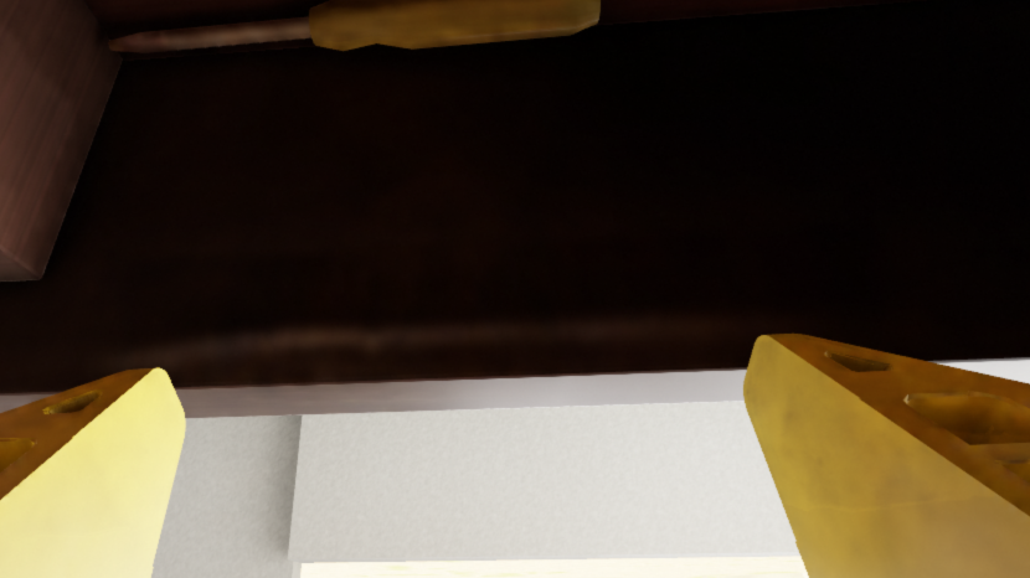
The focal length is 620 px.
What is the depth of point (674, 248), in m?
0.148
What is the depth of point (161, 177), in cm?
17.5
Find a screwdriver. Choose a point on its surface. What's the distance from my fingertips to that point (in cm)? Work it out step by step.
Where the fingertips would meet: at (456, 378), depth ≈ 9.7 cm
Screwdriver: at (410, 14), depth ≈ 17.0 cm
Forward = object depth − fingertip depth = 17.0 − 9.7 = 7.3 cm
Right of the fingertips ≈ -0.9 cm
Down from the fingertips ≈ -8.2 cm
Straight-line distance = √(forward² + right² + down²) = √(7.3² + (-0.9)² + (-8.2)²) = 11.0 cm
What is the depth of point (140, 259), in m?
0.160
